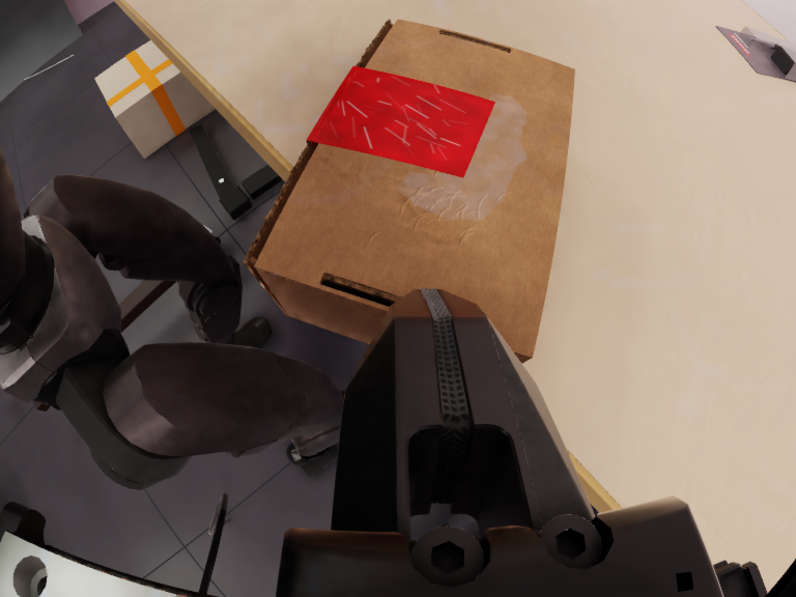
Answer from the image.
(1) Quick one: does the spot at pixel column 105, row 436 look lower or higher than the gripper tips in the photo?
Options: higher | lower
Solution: lower
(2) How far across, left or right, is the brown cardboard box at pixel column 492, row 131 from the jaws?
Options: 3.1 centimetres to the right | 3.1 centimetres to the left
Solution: 3.1 centimetres to the right
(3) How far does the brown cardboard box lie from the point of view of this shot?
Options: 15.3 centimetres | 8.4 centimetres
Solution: 15.3 centimetres
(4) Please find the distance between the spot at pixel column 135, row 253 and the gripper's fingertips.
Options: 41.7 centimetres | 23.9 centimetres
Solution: 41.7 centimetres
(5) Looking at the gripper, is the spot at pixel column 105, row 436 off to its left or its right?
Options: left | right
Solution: left
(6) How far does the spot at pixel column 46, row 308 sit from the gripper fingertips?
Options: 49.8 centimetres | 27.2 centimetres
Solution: 27.2 centimetres
